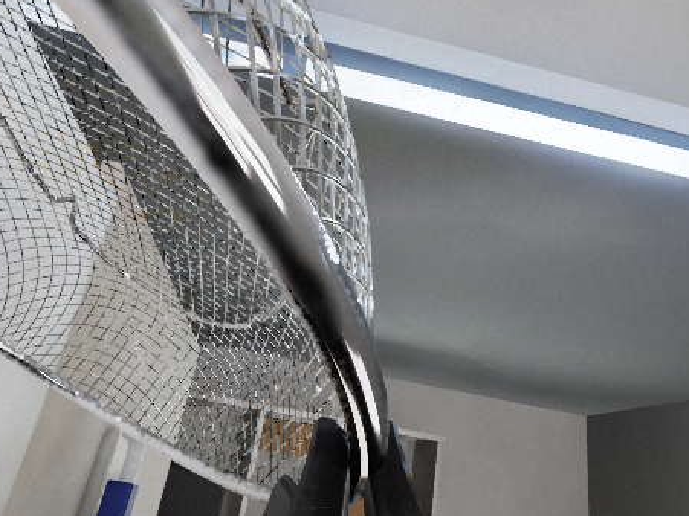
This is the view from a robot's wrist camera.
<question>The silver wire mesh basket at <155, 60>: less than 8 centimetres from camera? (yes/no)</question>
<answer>Yes.</answer>
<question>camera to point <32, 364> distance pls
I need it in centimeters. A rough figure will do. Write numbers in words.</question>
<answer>Twenty-eight centimetres.</answer>
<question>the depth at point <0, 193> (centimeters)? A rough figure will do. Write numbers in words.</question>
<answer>Forty-two centimetres.</answer>
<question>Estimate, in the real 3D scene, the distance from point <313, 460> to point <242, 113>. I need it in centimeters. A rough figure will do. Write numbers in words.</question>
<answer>Eight centimetres.</answer>
